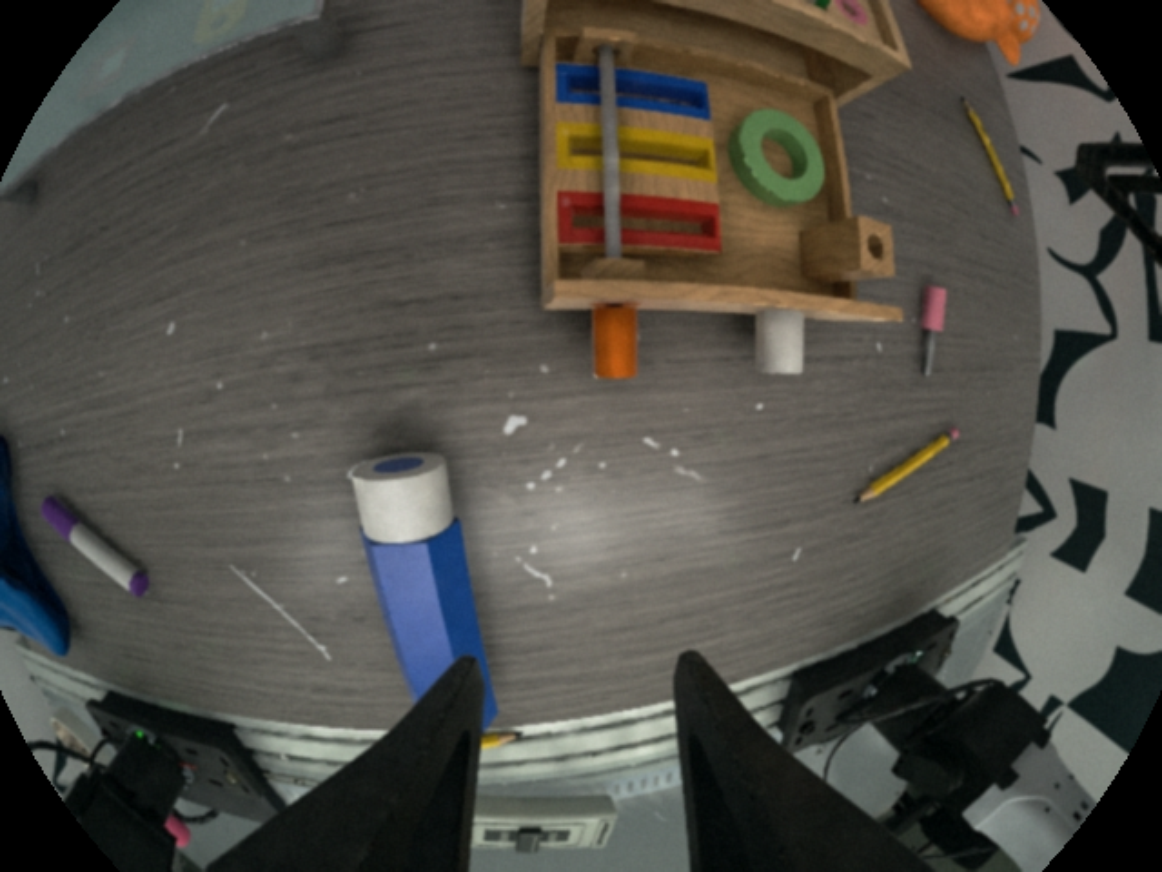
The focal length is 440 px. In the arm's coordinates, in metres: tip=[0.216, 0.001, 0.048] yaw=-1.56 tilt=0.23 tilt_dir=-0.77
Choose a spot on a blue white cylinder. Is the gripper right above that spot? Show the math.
Blue white cylinder: pixel (387, 484)
Going straight down, the gripper lands at: (538, 500)
Gap right in the image ≈ -0.058 m
Gap up in the image ≈ 0.026 m
Image right, in the arm's axes = (cos(yaw), sin(yaw)) = (cos(-1.56), sin(-1.56)) = (0.011, -1.000)
Image up, in the arm's axes = (-sin(yaw), cos(yaw)) = (1.000, 0.011)
Move = gap right × image right + gap up × image up = -0.058 × (0.011, -1.000) + 0.026 × (1.000, 0.011) = (0.025, 0.058) m
Target = tip + move = (0.216, 0.001) + (0.025, 0.058) = (0.241, 0.059) m
Length of the move = √(0.025² + 0.058²) = 0.063 m
Lined up (within 0.02 m)? 0.063 ≥ 0.02, so no
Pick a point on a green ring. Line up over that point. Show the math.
Green ring: pixel (772, 188)
Going straight down, the gripper lands at: (538, 500)
Gap right in the image ≈ 0.109 m
Gap up in the image ≈ 0.145 m
Image right, in the arm's axes = (cos(yaw), sin(yaw)) = (cos(-1.56), sin(-1.56)) = (0.011, -1.000)
Image up, in the arm's axes = (-sin(yaw), cos(yaw)) = (1.000, 0.011)
Move = gap right × image right + gap up × image up = 0.109 × (0.011, -1.000) + 0.145 × (1.000, 0.011) = (0.146, -0.107) m
Target = tip + move = (0.216, 0.001) + (0.146, -0.107) = (0.362, -0.106) m
Length of the move = √(0.146² + (-0.107)²) = 0.181 m
Lined up already (within 0.02 m)? 0.181 ≥ 0.02, so no
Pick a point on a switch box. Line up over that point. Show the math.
Switch box: pixel (563, 831)
Going straight down, the gripper lands at: (538, 500)
Gap right in the image ≈ -0.006 m, ignoring height (the point only appears right of the landing spot because of the viewpoint)
Gap up in the image ≈ -0.260 m
Image right, in the arm's axes = (cos(yaw), sin(yaw)) = (cos(-1.56), sin(-1.56)) = (0.011, -1.000)
Image up, in the arm's axes = (-sin(yaw), cos(yaw)) = (1.000, 0.011)
Move = gap right × image right + gap up × image up = -0.006 × (0.011, -1.000) + (-0.260) × (1.000, 0.011) = (-0.260, 0.003) m
Target = tip + move = (0.216, 0.001) + (-0.260, 0.003) = (-0.044, 0.004) m
Length of the move = √((-0.260)² + 0.003²) = 0.260 m
Lined up already (within 0.02 m)? 0.260 ≥ 0.02, so no
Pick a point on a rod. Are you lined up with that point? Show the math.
Rod: pixel (609, 93)
Going straight down, the gripper lands at: (538, 500)
Gap right in the image ≈ 0.030 m
Gap up in the image ≈ 0.175 m
Image right, in the arm's axes = (cos(yaw), sin(yaw)) = (cos(-1.56), sin(-1.56)) = (0.011, -1.000)
Image up, in the arm's axes = (-sin(yaw), cos(yaw)) = (1.000, 0.011)
Move = gap right × image right + gap up × image up = 0.030 × (0.011, -1.000) + 0.175 × (1.000, 0.011) = (0.175, -0.028) m
Target = tip + move = (0.216, 0.001) + (0.175, -0.028) = (0.391, -0.027) m
Length of the move = √(0.175² + (-0.028)²) = 0.177 m
Lined up (within 0.02 m)? 0.177 ≥ 0.02, so no
